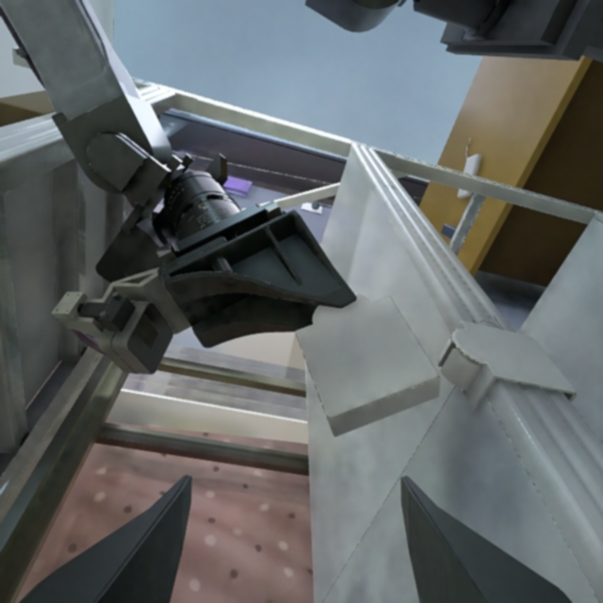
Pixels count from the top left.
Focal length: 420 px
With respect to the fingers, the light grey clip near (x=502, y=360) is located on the right.
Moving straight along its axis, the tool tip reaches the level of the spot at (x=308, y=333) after 7 centimeters.
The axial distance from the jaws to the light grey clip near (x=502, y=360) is 10 centimeters.
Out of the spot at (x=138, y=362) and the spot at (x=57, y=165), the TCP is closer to the spot at (x=138, y=362).
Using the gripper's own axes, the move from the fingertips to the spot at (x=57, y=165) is 24 centimeters left, 22 centimeters up and 25 centimeters forward.
